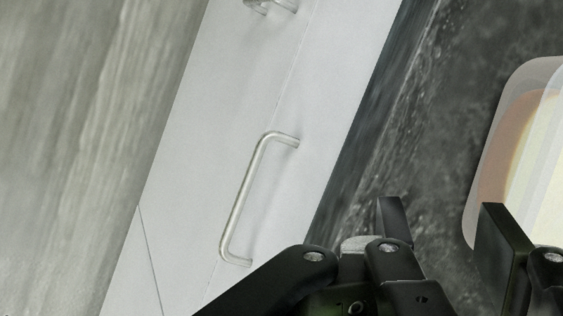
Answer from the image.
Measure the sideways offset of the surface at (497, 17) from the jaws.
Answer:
Right: 0.05 m
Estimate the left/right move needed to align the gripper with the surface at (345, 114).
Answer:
Left: 0.03 m
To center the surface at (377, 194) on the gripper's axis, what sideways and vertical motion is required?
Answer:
Left: 0.01 m / down: 0.03 m
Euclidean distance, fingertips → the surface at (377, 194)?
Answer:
0.11 m
